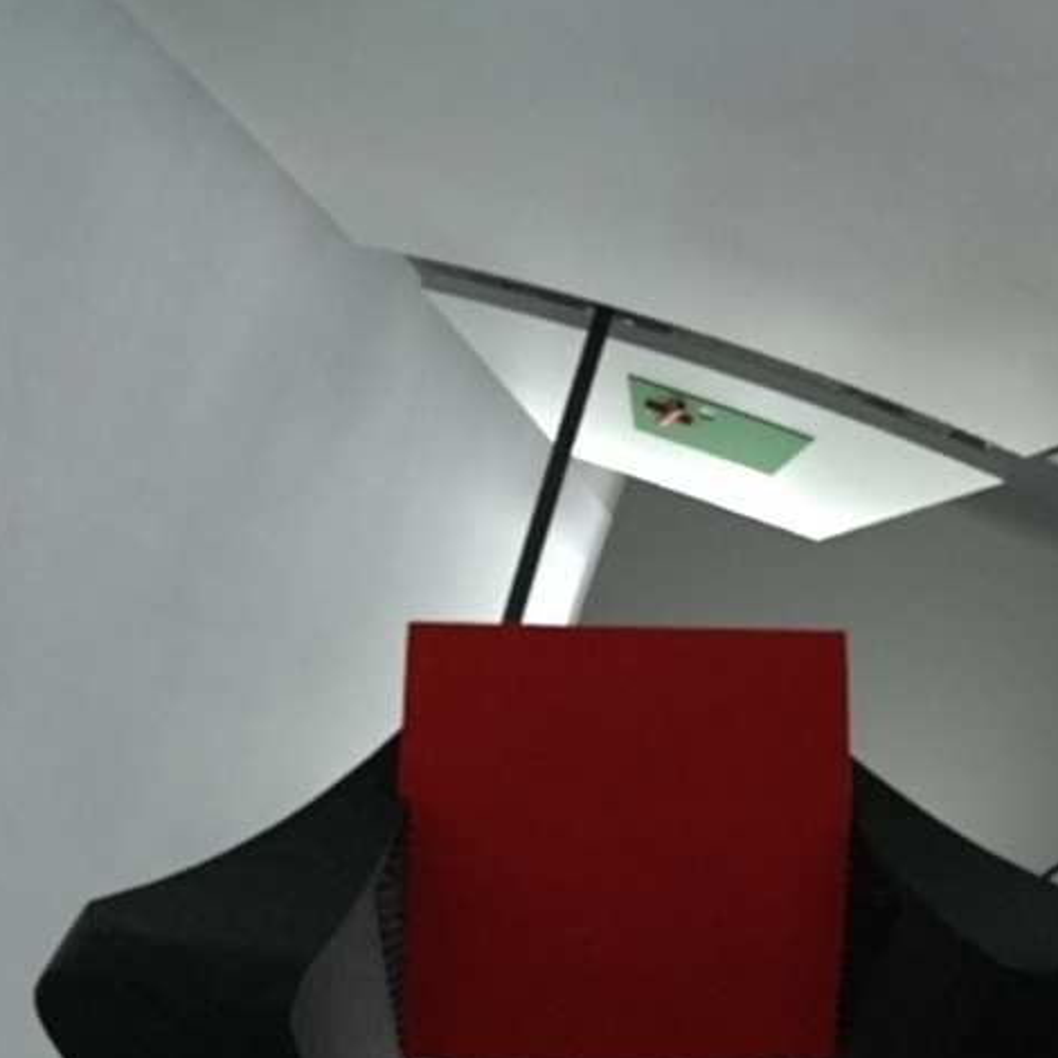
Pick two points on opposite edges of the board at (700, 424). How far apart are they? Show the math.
True size: about 21.0 cm
Endpoints: (630, 400), (794, 457)
Size in pixels = sqrt((794 - 630)^2 + (457 - 400)^2) = 174 px
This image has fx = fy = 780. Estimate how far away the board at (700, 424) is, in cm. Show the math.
Depth = focal length * true size / size in pixels = 780 * 21.0 / 174 = 94.1 cm
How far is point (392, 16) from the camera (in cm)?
26.8
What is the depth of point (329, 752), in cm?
104.6
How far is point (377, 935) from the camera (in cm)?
6.4
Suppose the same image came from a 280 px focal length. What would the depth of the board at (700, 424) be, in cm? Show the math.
Depth = focal length * true size / size in pixels = 280 * 21.0 / 174 = 33.8 cm
